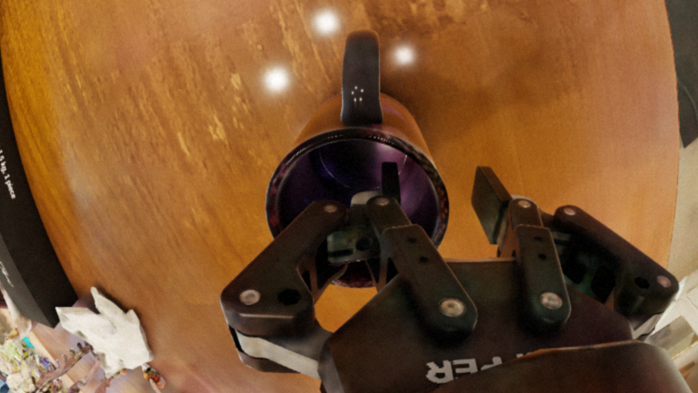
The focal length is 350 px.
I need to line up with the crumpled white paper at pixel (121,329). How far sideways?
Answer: 327 mm to the left
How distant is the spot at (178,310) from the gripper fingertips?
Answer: 313 mm
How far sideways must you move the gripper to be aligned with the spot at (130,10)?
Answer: 215 mm to the left
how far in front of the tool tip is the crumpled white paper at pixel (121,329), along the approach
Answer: 41 mm
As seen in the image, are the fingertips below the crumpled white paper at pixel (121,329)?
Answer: no
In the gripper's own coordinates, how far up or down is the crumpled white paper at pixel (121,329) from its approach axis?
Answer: 225 mm down
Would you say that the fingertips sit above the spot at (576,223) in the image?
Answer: yes
